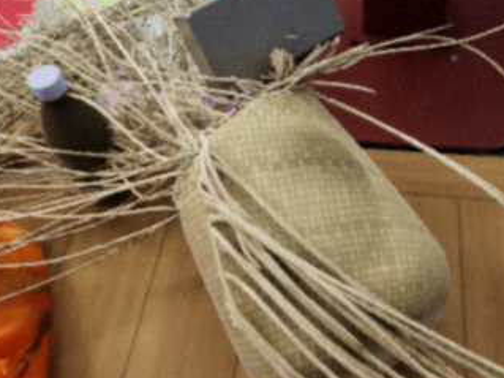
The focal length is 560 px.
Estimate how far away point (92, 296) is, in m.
0.63
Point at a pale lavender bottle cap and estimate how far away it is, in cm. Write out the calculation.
Position in the image: (41, 83)
Edge pixels: (37, 68), (57, 97)
Size in pixels = sqrt((57 - 37)^2 + (97 - 68)^2) = 35 px
True size ≈ 3.6 cm
Distance from the camera = focal length * true size / size in pixels = 560 * 3.6 / 35 = 57.6 cm
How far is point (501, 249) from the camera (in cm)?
63.0
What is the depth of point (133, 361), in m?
0.59
